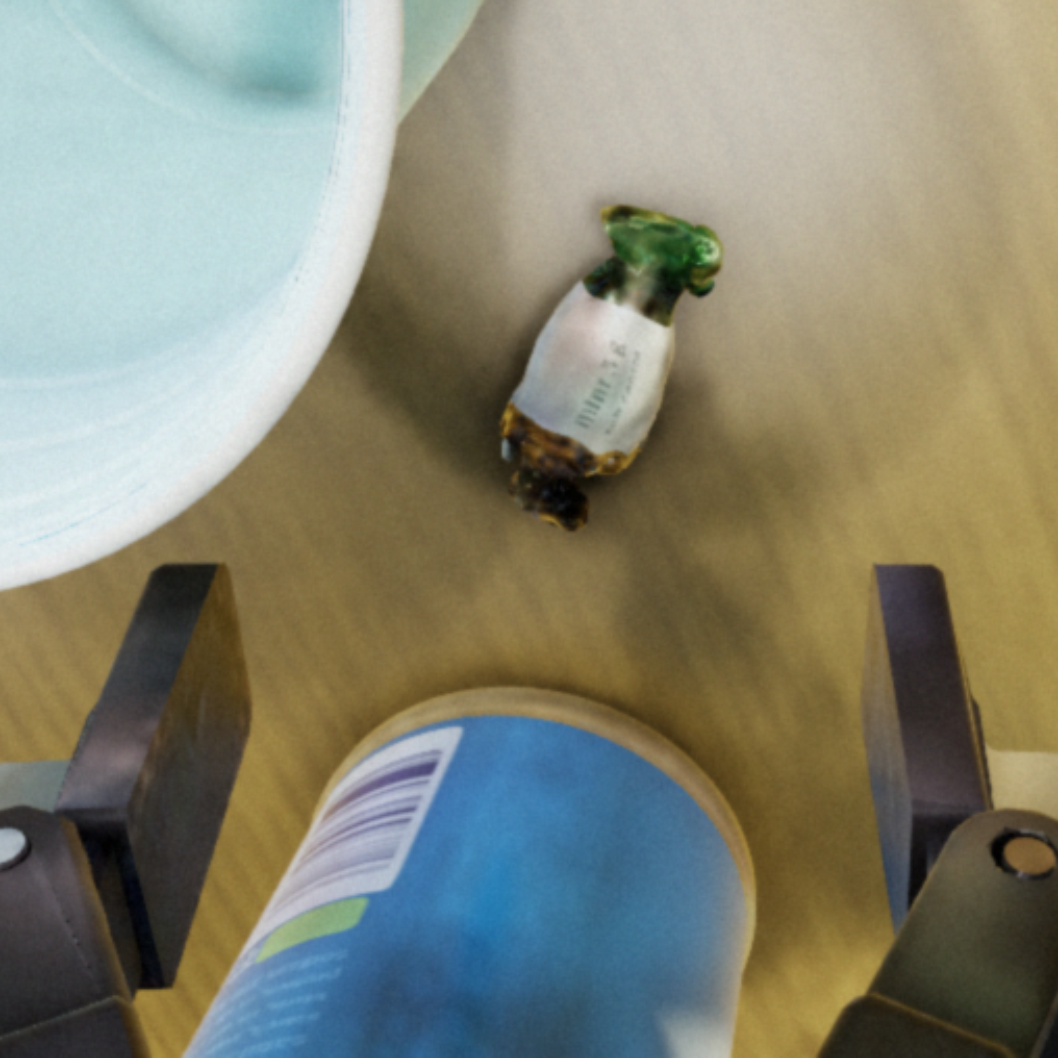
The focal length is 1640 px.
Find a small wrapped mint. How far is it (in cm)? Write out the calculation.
Location: (577, 369)
Endpoints: (539, 335), (662, 390)
Size in pixels = √((662 - 539)² + (390 - 335)²) = 135 px
True size ≈ 1.9 cm
Depth = focal length · true size / size in pixels = 1640 · 1.9 / 135 = 23.1 cm
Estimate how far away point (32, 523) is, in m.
0.127
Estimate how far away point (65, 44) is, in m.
0.212
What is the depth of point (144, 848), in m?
0.139
